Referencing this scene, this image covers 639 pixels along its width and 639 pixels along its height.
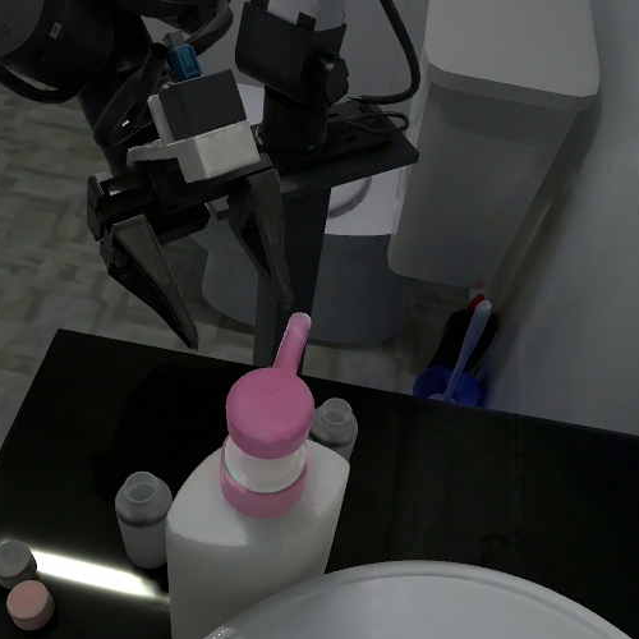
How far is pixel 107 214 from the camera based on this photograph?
44.0 centimetres

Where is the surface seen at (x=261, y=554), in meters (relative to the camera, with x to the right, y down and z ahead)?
(-0.024, 0.098, 0.313)

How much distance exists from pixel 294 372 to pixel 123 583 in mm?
268

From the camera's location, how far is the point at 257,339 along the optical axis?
995 mm

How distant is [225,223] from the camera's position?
1241 millimetres

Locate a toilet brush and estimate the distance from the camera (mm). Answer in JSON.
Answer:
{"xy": [472, 340], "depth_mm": 1201}

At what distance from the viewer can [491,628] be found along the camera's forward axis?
0.353 meters

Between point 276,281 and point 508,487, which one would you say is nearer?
point 276,281

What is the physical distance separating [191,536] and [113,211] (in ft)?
0.698

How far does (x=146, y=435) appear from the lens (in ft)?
1.765

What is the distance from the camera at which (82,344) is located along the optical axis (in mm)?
579

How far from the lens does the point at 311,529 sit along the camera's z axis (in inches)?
12.57

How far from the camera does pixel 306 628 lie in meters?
0.346

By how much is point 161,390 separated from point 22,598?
0.569 feet

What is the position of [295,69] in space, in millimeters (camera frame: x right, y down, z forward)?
(-19, -205, 611)

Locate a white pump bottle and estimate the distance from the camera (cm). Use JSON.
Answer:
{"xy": [261, 528], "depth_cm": 30.7}

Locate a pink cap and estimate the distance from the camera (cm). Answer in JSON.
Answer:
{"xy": [36, 598], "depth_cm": 44.3}

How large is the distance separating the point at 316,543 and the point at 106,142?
231 millimetres

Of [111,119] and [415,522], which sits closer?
[111,119]

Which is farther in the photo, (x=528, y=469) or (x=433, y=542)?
(x=528, y=469)
